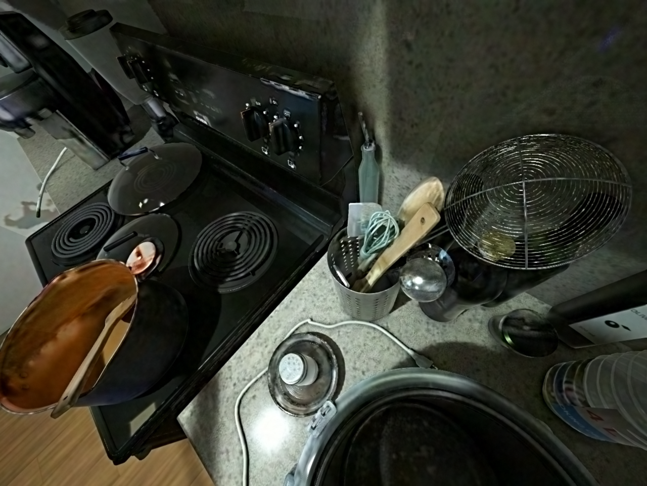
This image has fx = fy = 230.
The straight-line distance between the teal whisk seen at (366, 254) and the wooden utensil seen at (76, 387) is 433 mm.
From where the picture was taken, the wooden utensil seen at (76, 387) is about 298 mm away.
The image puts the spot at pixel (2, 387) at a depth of 336 mm.
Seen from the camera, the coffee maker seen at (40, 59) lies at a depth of 690 mm.
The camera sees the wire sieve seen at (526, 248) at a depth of 225 mm.
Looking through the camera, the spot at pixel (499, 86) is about 255 mm away.
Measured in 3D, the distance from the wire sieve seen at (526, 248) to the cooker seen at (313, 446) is 279 mm.
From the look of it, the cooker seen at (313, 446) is 220 mm from the camera.
